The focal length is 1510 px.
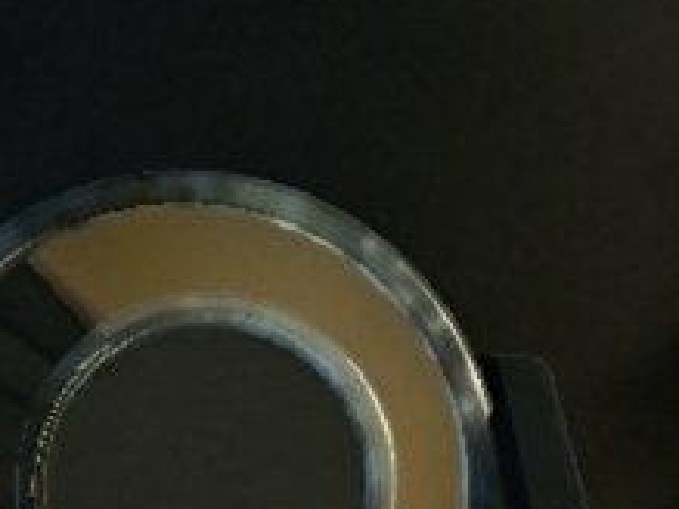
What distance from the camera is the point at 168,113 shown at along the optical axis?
23.5cm

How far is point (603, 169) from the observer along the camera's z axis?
0.24 m

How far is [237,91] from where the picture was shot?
23.6 cm

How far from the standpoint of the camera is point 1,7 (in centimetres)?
23.7

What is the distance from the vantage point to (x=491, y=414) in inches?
4.57

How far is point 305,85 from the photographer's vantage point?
0.24m

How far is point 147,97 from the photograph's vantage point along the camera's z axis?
0.23m

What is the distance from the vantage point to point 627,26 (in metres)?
0.24
